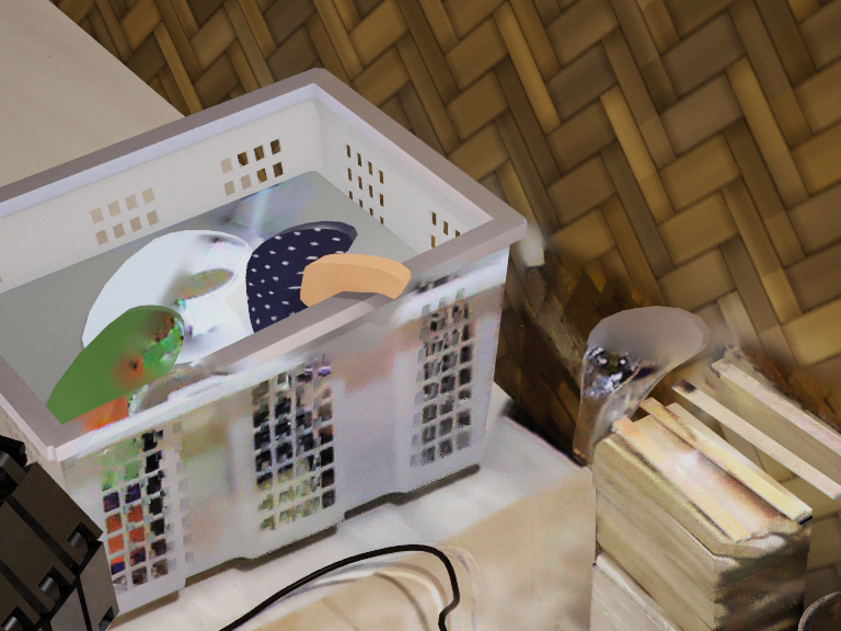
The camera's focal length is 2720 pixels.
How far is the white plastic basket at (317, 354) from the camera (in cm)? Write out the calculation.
Actual span: about 30.4 cm
Opposite edges: (176, 120), (344, 521)
Span in the image = sqrt((344 - 176)^2 + (521 - 120)^2) = 435 px
Distance = focal length * actual span / span in the image = 2720 * 30.4 / 435 = 190.1 cm
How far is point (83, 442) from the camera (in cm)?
164.0
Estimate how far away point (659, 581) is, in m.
1.599
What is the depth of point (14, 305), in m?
1.848
